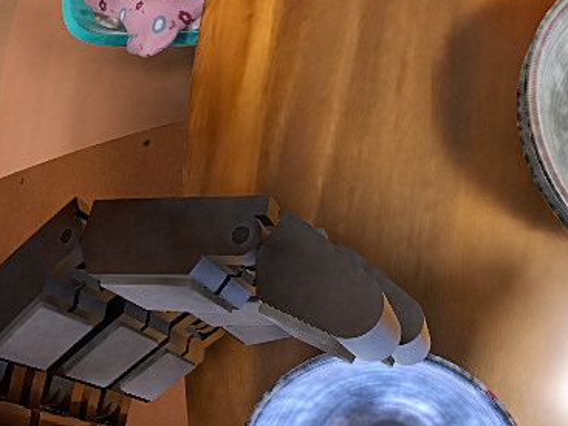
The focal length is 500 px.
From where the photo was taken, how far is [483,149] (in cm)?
21.6

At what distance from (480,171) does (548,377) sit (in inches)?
4.05

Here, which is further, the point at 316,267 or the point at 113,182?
the point at 113,182

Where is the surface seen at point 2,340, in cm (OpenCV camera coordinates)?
(-9.6, 3.6, 14.5)

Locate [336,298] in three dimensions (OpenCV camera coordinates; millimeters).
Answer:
(12, 19, 108)

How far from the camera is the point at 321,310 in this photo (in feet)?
0.35

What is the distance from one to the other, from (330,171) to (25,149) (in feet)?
4.21

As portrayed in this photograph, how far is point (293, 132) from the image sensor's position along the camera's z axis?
0.24 m

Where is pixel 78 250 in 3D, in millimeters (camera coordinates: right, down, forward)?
(-64, 9, 145)

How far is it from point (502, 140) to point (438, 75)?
0.144ft

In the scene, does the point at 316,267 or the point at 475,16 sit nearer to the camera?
the point at 316,267

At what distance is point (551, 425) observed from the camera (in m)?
0.19

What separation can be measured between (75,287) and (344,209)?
0.13m

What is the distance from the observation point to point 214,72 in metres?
0.26

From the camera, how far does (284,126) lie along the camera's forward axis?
24.6cm

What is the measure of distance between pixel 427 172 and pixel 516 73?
6.6 centimetres

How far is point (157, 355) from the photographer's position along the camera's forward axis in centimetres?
20.6

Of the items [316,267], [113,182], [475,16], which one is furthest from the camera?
[113,182]

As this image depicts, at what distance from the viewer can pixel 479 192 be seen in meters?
0.21

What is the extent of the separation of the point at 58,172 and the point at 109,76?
0.47m

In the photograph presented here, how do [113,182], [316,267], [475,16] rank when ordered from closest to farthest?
[316,267]
[475,16]
[113,182]

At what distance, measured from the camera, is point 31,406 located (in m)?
0.17

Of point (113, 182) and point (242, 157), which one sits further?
point (113, 182)
